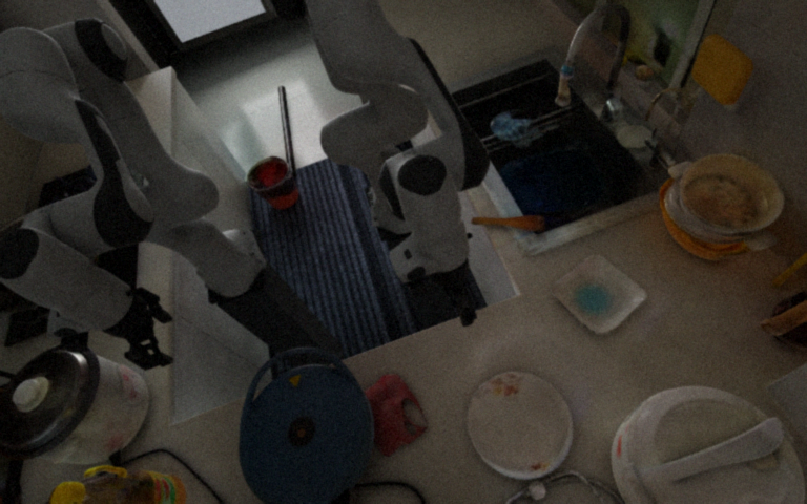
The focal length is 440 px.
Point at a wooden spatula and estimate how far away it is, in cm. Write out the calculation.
Pixel: (526, 226)
Edge pixels: (470, 223), (544, 223)
Span in the image = 544 − 470 = 74 px
Actual span ≈ 19.5 cm
Distance from the camera = focal length × actual span ÷ span in the image = 440 × 19.5 ÷ 74 = 115.9 cm
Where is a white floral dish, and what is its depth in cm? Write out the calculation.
Pixel: (516, 410)
Edge pixels: (484, 461), (555, 390)
Span in the image = √((555 − 484)² + (461 − 390)²) = 100 px
Actual span ≈ 20.8 cm
Distance from the camera = focal length × actual span ÷ span in the image = 440 × 20.8 ÷ 100 = 91.5 cm
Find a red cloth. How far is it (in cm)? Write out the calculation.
Pixel: (392, 436)
Edge pixels: (374, 384), (409, 443)
Span in the image = √((409 − 374)² + (443 − 384)²) = 69 px
Actual span ≈ 15.3 cm
Distance from the camera = focal length × actual span ÷ span in the image = 440 × 15.3 ÷ 69 = 97.6 cm
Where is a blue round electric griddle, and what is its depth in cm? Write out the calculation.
Pixel: (278, 429)
Edge pixels: (239, 425), (373, 425)
Span in the image = 373 − 239 = 134 px
Actual span ≈ 30.0 cm
Distance from the camera = focal length × actual span ÷ span in the image = 440 × 30.0 ÷ 134 = 98.5 cm
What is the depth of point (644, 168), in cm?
122.4
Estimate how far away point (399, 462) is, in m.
0.950
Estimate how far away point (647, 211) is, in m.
1.150
